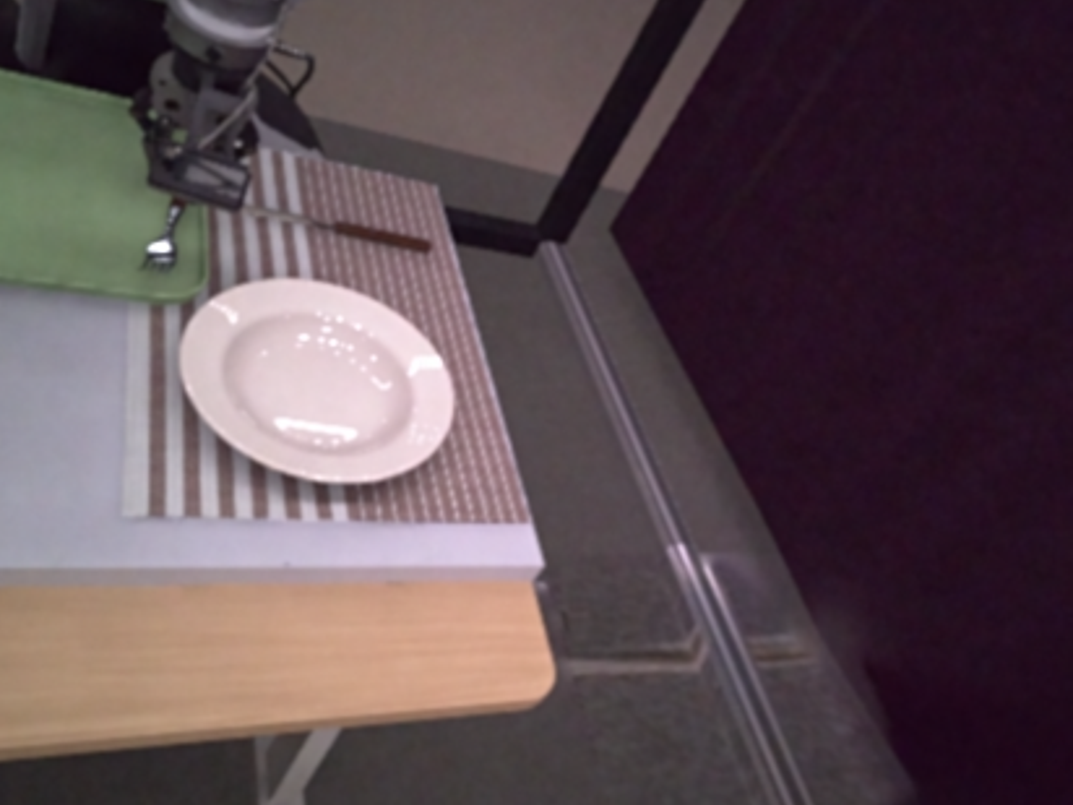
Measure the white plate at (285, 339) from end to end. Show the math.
Actual span ≈ 21.3 cm
Edges: (182, 336), (450, 425)
Span in the image = √((450 − 182)² + (425 − 336)²) = 282 px
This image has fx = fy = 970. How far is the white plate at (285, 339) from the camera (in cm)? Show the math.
Distance = focal length × actual span ÷ span in the image = 970 × 21.3 ÷ 282 = 73.3 cm
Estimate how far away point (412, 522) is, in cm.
76.2
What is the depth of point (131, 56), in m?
1.197
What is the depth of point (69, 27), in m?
1.149
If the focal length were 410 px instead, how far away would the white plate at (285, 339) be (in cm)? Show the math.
Distance = focal length × actual span ÷ span in the image = 410 × 21.3 ÷ 282 = 31.0 cm
